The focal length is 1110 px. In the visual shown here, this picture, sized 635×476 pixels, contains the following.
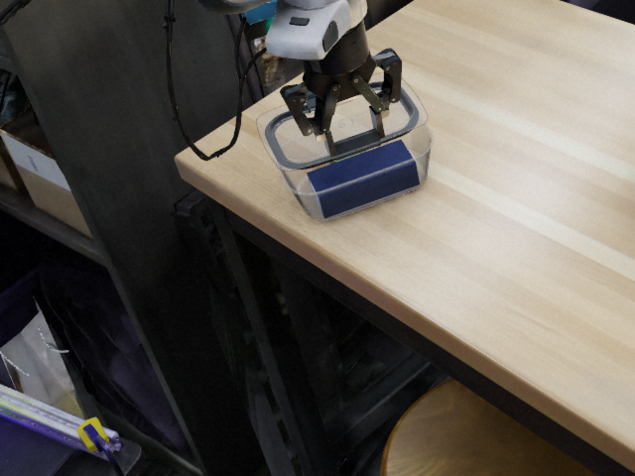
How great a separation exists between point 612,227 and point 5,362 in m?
1.361

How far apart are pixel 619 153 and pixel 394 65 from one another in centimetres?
31.9

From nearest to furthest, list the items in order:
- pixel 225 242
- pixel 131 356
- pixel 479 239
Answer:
pixel 479 239 → pixel 225 242 → pixel 131 356

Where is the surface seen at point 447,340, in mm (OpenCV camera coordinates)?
(142, 112, 1207)

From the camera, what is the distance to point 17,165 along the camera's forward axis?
1.947m

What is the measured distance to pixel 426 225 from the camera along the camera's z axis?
4.379ft

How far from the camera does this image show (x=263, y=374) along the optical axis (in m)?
1.998

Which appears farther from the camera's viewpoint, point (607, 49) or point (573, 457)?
point (607, 49)

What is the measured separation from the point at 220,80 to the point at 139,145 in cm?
19.3

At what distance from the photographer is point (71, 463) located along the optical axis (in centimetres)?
126.9

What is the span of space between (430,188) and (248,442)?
1055 millimetres

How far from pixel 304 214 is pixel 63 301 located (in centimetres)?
94.5

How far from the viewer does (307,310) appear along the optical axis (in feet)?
7.485

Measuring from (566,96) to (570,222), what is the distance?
9.93 inches

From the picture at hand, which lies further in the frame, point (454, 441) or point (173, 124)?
point (173, 124)

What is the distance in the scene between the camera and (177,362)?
2.039 m

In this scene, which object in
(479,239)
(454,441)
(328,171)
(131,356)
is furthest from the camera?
(131,356)

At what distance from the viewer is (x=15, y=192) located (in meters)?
2.070

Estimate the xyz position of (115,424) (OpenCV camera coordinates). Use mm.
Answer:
(-452, 419, 2480)

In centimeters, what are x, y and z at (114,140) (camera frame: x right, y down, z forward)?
(-32.3, -15.5, 176.1)

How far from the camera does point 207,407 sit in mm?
2145

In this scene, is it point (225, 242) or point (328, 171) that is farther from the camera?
point (225, 242)

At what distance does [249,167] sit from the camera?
4.928 ft
